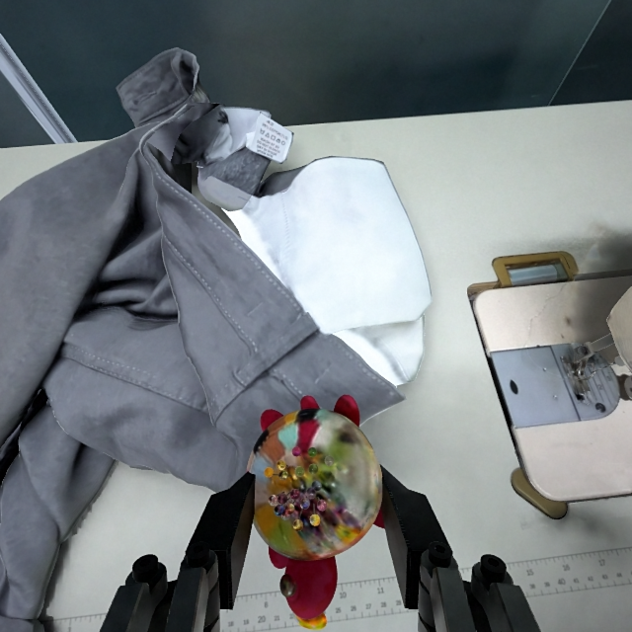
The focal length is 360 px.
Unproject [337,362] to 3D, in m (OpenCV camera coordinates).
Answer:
(0.014, 0.030, 0.235)

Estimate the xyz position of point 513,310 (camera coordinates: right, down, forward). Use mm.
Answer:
(177, -5, 325)

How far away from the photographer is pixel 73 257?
26.6cm

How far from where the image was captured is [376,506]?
14.1cm

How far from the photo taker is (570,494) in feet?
0.86

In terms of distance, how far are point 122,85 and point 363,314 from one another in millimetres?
377

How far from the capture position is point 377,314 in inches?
10.93

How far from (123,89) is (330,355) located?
1.286ft

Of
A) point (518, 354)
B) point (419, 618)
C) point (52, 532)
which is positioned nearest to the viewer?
point (419, 618)

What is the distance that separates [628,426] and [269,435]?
0.970 feet

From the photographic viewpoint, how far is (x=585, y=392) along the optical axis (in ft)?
0.96

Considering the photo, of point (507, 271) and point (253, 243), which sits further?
point (507, 271)

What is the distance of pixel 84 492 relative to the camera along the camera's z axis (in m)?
0.25

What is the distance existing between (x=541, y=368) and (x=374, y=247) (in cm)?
17.3

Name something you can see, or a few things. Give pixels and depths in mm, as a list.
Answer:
- multicoloured toy [317,522]: 126 mm
- sewing machine slide plate [538,367]: 303 mm

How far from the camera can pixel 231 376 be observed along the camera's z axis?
8.98 inches

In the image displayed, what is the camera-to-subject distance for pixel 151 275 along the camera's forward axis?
0.30m

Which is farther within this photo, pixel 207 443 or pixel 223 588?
pixel 207 443
